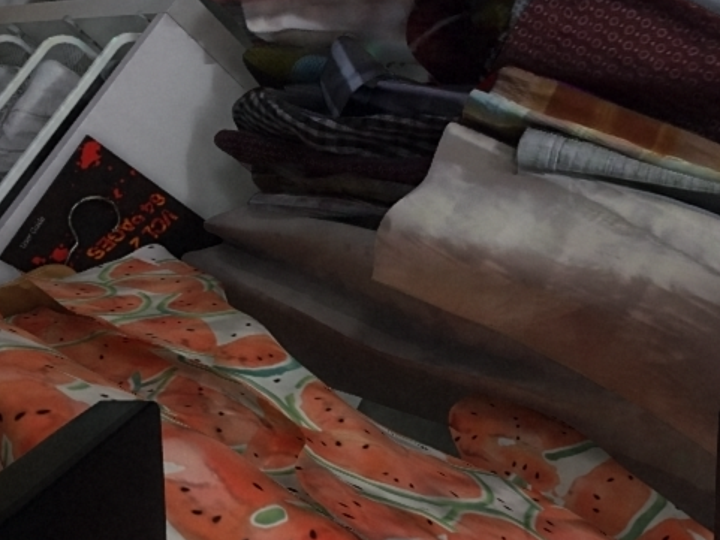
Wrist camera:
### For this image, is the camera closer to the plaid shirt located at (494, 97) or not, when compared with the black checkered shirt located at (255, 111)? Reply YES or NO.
YES

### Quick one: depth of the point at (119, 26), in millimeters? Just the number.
926

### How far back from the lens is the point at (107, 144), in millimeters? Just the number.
805

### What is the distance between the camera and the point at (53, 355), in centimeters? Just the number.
43.5

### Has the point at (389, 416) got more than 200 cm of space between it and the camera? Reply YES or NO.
NO

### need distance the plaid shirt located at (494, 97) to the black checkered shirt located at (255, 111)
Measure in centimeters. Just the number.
36.5

